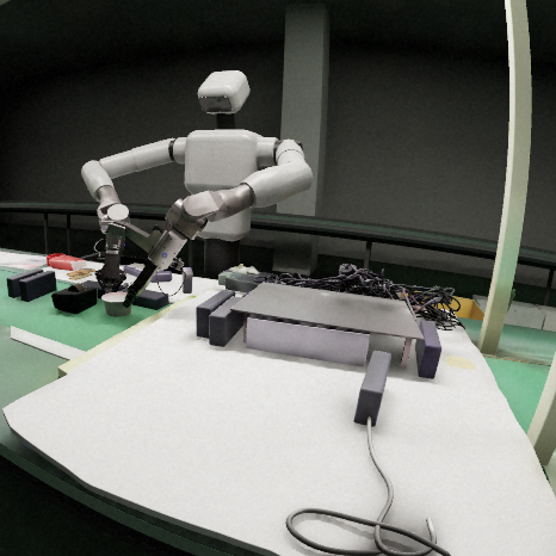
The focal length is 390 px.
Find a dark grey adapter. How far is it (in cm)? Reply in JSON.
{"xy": [376, 366], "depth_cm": 54.6}
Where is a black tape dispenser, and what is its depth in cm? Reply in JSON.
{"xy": [73, 298], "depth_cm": 95.1}
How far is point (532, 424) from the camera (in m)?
0.449
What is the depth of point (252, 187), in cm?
92.3
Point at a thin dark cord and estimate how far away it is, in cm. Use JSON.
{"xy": [292, 514], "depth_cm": 32.8}
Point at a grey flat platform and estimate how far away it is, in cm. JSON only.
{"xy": [278, 321], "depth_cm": 71.0}
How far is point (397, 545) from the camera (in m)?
0.292
